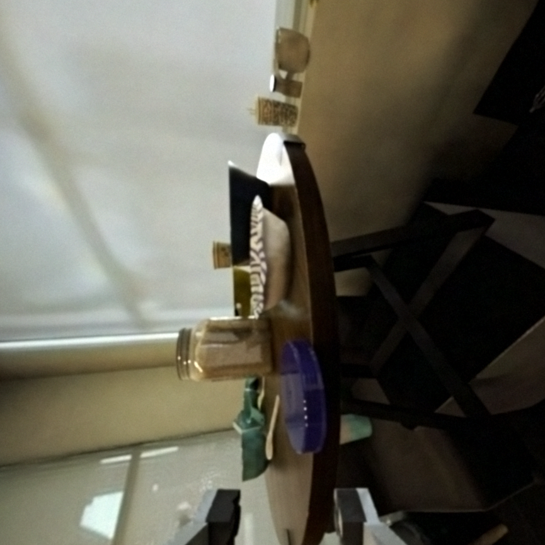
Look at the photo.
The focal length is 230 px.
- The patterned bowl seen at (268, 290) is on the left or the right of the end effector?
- Left
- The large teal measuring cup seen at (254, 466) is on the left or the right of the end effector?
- Left
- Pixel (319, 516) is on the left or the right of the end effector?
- Right
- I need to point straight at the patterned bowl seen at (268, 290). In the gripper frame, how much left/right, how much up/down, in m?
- Left: 0.025 m and up: 0.097 m
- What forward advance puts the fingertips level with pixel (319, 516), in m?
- ~0.110 m
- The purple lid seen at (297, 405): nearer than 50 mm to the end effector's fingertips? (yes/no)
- No
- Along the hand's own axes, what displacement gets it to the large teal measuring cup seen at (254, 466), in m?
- Left: 0.077 m, down: 0.248 m and forward: 0.333 m
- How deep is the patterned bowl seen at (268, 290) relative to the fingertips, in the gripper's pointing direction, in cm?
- ~14.6 cm
